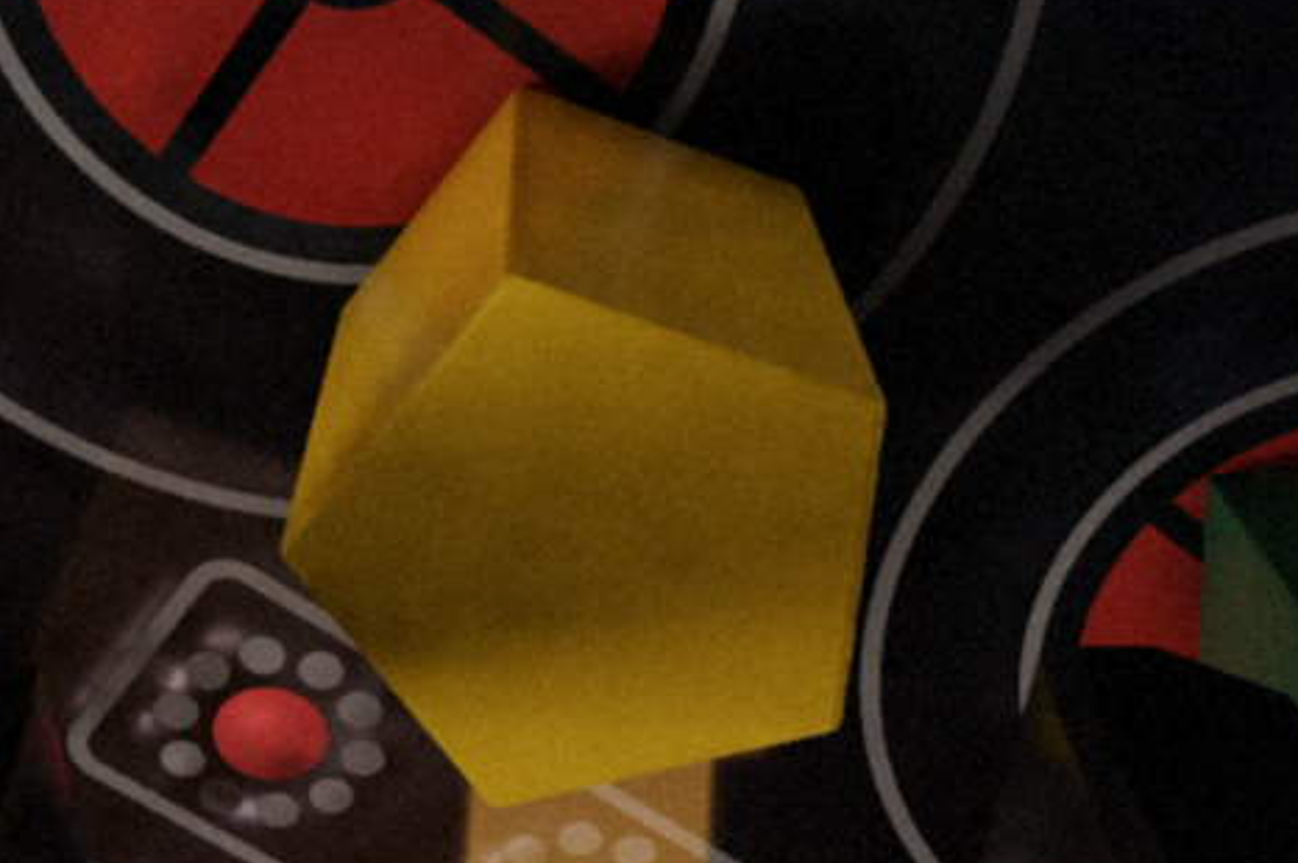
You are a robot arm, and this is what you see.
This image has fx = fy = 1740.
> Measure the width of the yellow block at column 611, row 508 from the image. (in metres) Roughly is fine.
0.04 m
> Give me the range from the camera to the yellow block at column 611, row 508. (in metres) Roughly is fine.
0.11 m
